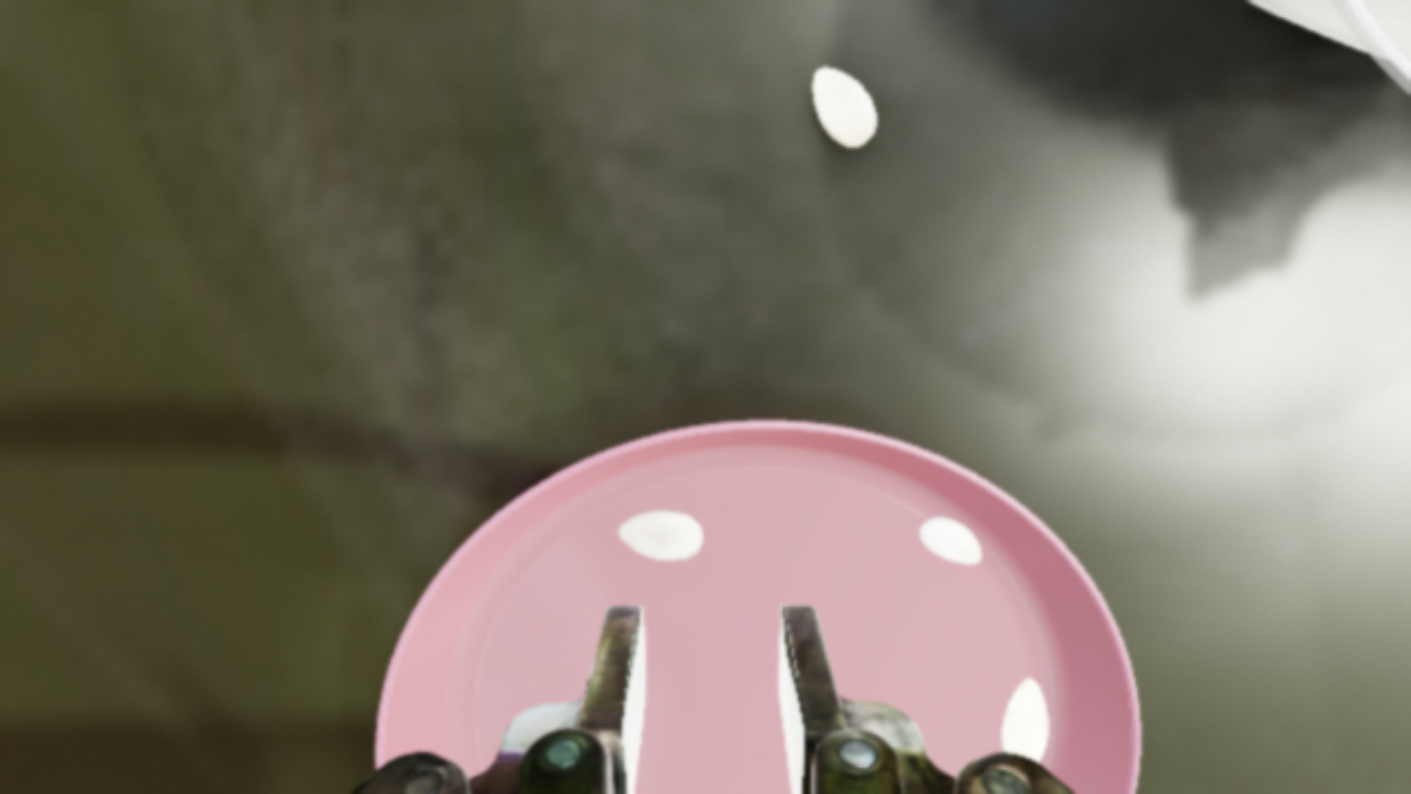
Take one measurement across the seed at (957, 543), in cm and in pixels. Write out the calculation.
Physical size ~ 1.7 cm
Edges: (921, 525), (980, 555)
Size in pixels = sqrt((980 - 921)**2 + (555 - 525)**2) = 66 px
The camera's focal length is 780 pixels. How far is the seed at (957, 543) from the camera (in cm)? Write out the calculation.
Distance from the camera = focal length * physical size / size in pixels = 780 * 1.7 / 66 = 20.1 cm
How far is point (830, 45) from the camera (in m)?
0.169
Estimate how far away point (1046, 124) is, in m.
0.174
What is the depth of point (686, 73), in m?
0.171
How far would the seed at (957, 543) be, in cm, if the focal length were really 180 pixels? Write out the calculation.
Distance from the camera = focal length * physical size / size in pixels = 180 * 1.7 / 66 = 4.6 cm
